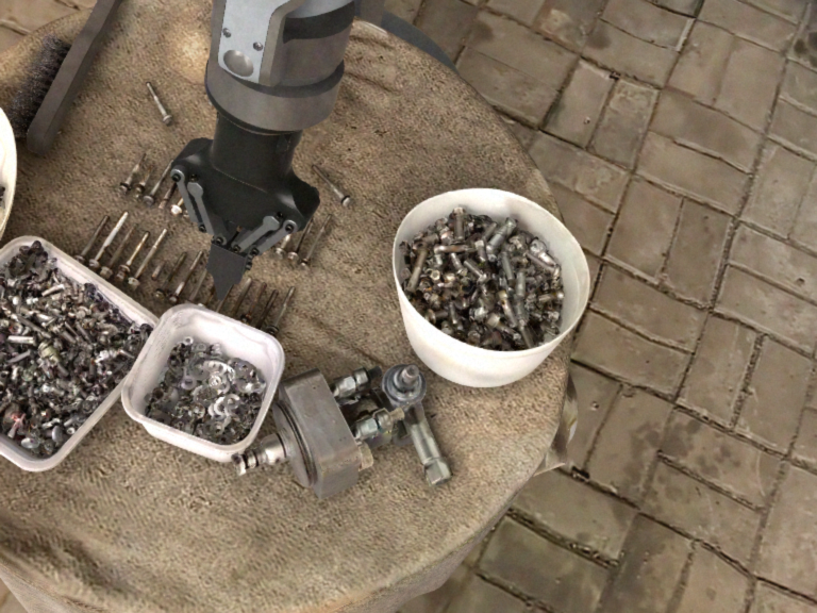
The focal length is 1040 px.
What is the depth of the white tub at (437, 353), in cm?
83.4
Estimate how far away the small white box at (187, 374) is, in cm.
75.8
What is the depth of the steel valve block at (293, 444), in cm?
77.7
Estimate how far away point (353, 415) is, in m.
0.79
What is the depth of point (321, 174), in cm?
92.6
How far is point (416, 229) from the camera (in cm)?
83.5
